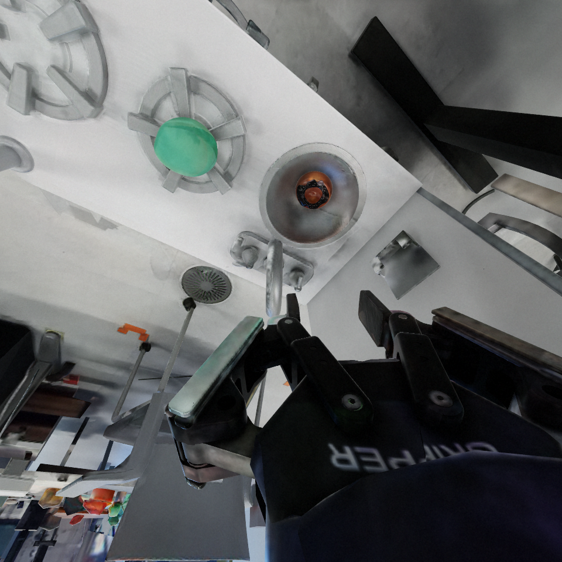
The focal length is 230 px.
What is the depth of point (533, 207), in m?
0.84
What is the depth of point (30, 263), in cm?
95.6
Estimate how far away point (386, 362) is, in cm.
9.2
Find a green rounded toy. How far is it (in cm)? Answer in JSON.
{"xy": [175, 144], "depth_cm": 24.9}
